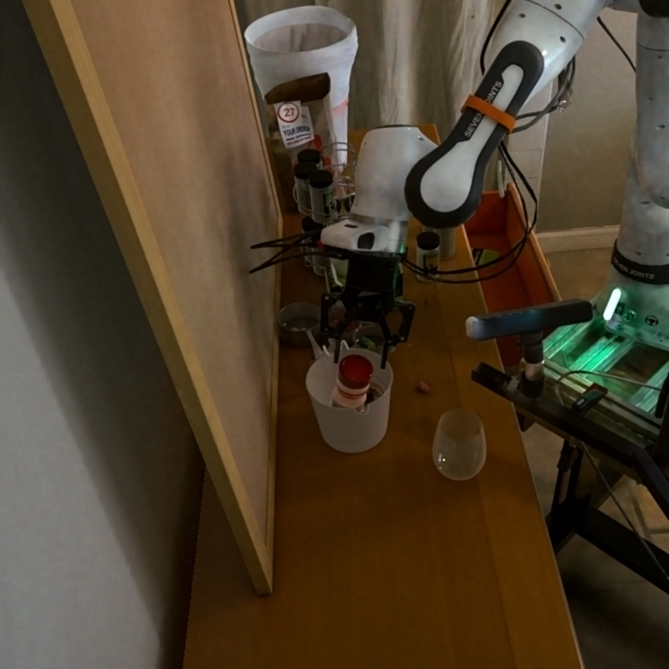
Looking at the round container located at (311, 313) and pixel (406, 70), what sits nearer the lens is the round container located at (311, 313).
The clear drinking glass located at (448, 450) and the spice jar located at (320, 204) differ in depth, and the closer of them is the clear drinking glass.
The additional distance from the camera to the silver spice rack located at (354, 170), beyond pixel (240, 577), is 0.41 meters.
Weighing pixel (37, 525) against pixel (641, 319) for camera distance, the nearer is pixel (37, 525).
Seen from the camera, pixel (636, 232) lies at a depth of 1.37 meters.
